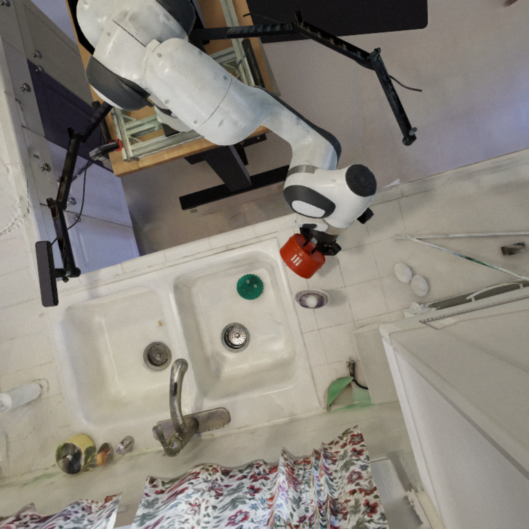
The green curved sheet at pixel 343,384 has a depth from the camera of 1.16 metres.
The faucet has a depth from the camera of 1.23 metres.
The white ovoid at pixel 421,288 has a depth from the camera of 1.11 metres.
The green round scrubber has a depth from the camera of 1.39 metres.
